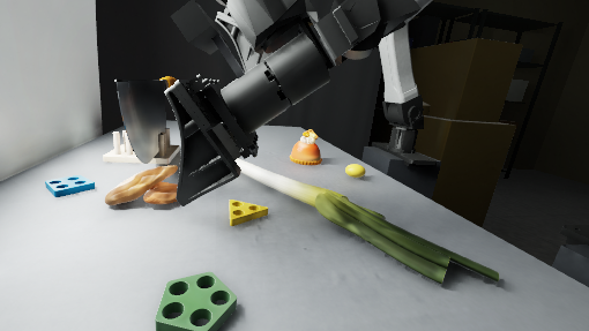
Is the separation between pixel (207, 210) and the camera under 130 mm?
no
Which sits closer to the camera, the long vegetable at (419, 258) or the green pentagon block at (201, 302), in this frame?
Pretty sure it's the green pentagon block.
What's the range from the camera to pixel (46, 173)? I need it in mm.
It's 352 mm away.
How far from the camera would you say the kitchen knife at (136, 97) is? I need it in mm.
328 mm, roughly.
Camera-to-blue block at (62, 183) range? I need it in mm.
About 306 mm.
